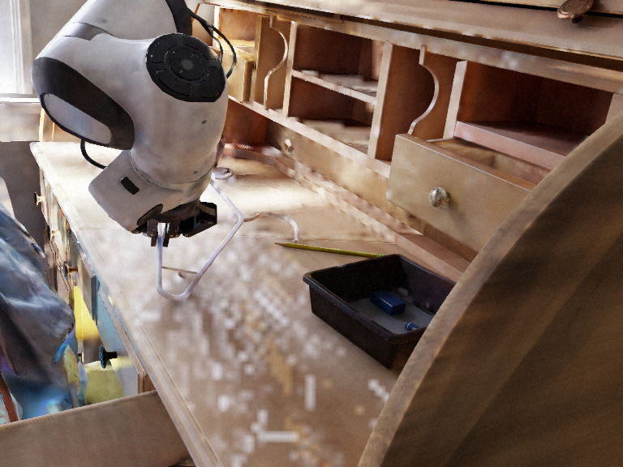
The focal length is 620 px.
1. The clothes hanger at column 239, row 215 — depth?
951 millimetres
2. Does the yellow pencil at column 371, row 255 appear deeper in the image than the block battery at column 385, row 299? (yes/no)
yes
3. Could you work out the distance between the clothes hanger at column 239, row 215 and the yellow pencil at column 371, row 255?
213 millimetres
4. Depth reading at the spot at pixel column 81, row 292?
999 millimetres
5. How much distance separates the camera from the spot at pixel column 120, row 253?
878 millimetres
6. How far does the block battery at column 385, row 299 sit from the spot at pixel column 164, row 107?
401 millimetres
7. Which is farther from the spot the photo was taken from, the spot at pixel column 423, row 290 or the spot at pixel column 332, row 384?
the spot at pixel column 423, row 290
